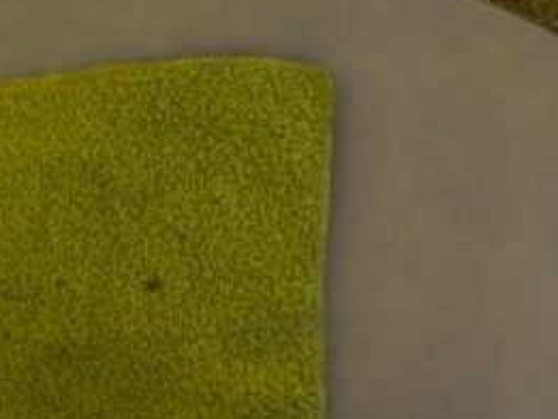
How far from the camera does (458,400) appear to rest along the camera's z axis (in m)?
0.145

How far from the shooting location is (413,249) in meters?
0.154

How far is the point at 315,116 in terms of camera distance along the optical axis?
15.7 centimetres

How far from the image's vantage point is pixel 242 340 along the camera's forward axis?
14.6cm

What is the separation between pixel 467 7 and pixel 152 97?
0.404ft

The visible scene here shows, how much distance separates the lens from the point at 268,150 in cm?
15.5

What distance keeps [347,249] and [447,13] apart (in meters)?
0.101

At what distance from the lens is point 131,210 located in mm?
154

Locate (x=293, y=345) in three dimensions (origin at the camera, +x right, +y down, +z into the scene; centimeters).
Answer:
(0.5, 4.2, 14.6)

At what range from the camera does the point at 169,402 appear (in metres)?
0.142

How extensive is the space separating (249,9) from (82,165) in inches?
3.23

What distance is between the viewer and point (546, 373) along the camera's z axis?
145 millimetres

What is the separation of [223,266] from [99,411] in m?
0.066

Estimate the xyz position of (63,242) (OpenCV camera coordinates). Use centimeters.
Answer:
(-7.4, 0.9, 15.3)

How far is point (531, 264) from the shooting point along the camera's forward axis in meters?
0.152

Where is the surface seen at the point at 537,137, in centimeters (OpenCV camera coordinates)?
(9.5, -3.0, 16.0)
